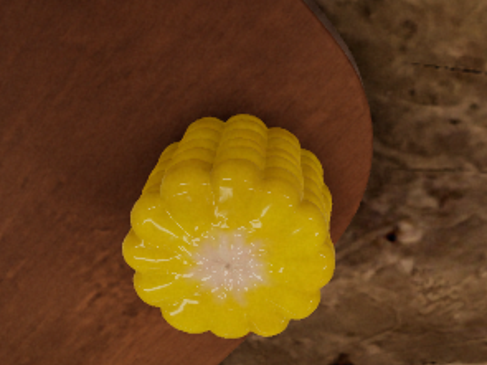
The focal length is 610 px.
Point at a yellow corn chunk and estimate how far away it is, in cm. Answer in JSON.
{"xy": [230, 187], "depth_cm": 11.8}
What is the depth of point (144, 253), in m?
0.126
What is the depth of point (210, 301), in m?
0.132
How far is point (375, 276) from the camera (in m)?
0.191
